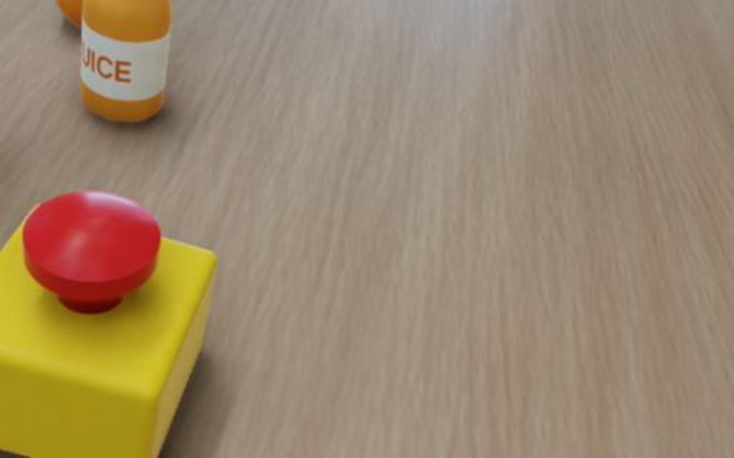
Taking 22 centimeters as the threshold, is the toy juice bottle at [115, 33] beyond it from the camera? Yes or no? Answer: Yes
Quick one: depth of pixel [337, 309]? Answer: About 35.2 centimeters
Kindly provide the distance between the toy juice bottle at [115, 33] and pixel [6, 171]. Answer: About 8.2 centimeters
whether pixel [66, 312] is farther from the viewer than pixel [518, 295]
Yes or no? Answer: No
In this image, which is closer: pixel [93, 454] or pixel [105, 57]? Answer: Pixel [93, 454]
